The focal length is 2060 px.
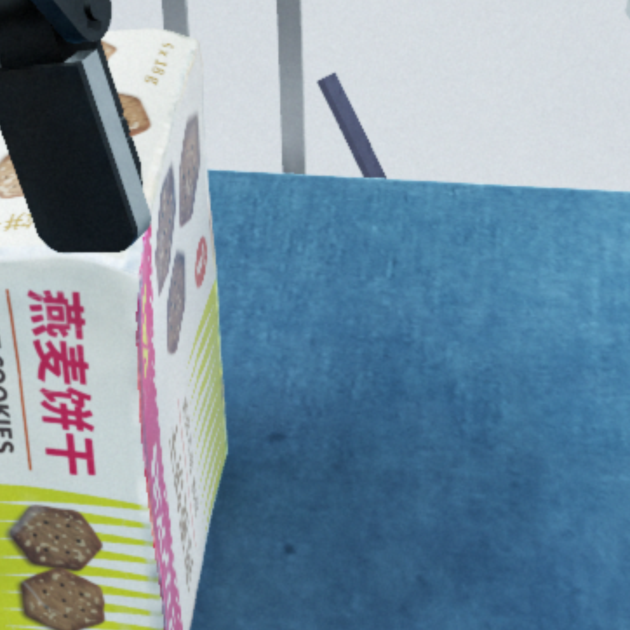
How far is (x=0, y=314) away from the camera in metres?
0.46

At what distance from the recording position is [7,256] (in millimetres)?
447

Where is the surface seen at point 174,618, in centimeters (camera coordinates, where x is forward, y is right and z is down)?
(53.6, -3.6, 7.8)

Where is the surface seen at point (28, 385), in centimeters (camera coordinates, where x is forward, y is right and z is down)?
(47.1, -6.6, 1.6)

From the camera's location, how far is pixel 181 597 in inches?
21.49

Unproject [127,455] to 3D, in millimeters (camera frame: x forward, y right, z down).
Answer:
(479, -43, 32)

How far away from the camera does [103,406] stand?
47.0 cm

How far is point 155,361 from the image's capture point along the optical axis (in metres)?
0.49

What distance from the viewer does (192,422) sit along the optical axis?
55.7 cm

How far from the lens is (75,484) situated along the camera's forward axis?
48.9 centimetres

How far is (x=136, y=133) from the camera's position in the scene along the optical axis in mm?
480

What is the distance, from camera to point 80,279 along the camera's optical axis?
17.67 inches
